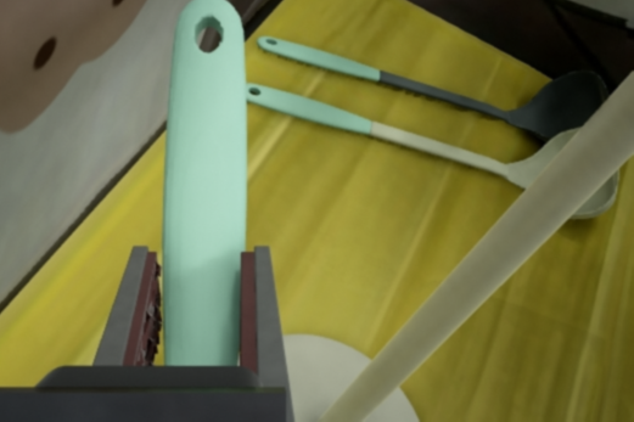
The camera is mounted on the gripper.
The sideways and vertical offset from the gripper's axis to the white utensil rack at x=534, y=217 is 12.0 centimetres right and 4.0 centimetres down.
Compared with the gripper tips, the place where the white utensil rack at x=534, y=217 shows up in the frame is higher.
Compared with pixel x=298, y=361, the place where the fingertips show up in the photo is higher.
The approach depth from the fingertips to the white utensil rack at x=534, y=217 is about 11.5 centimetres.
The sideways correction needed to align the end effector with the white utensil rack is 12.0 centimetres right.
